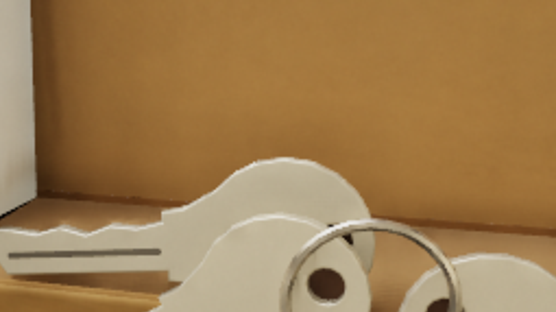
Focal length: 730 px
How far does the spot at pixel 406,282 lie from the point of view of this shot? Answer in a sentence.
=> The range from the camera to the spot at pixel 406,282 is 10.4 centimeters.
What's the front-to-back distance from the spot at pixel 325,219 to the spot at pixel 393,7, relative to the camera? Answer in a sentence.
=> From the viewpoint, the spot at pixel 393,7 is farther than the spot at pixel 325,219 by approximately 3.5 centimeters.
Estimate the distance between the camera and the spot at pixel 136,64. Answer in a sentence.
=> Relative to the camera, the spot at pixel 136,64 sits at a depth of 13.1 centimeters.
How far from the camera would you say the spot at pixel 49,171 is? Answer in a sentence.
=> From the lens, the spot at pixel 49,171 is about 13.6 centimeters away.
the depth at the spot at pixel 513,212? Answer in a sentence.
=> The camera sees the spot at pixel 513,212 at a depth of 12.8 centimeters.
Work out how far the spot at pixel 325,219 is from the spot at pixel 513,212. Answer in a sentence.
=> Between the spot at pixel 325,219 and the spot at pixel 513,212, the distance is 5.1 centimeters.
